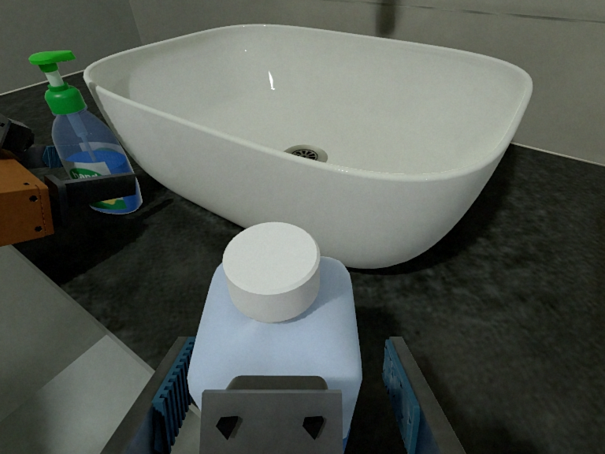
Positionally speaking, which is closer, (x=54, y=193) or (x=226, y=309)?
(x=226, y=309)

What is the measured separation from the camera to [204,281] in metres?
0.31

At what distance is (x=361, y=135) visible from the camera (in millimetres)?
477

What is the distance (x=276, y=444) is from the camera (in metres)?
0.06

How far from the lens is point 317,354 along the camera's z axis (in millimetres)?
114

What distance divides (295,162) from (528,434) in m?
0.23

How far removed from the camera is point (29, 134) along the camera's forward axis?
0.29 metres

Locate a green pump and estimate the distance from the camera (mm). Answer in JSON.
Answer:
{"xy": [61, 94], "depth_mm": 296}

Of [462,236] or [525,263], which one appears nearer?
[525,263]

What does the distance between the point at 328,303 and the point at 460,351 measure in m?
0.19

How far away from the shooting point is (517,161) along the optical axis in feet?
1.51

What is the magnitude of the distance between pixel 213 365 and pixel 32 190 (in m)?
0.23

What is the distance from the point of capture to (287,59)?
54.8cm

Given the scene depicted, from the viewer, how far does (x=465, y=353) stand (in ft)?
0.84

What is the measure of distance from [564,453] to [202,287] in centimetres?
28.8

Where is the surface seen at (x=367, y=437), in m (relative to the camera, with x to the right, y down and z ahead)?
(0.042, 0.136, 0.215)

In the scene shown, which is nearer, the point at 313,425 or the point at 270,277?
the point at 313,425

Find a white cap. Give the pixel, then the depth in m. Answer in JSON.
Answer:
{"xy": [285, 264], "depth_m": 0.108}

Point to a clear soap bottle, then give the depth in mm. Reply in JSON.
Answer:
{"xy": [75, 133], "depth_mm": 314}

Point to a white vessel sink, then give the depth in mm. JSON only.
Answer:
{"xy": [345, 152], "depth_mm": 449}

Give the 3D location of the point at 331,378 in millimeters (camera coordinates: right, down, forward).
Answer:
(10, 52, 114)
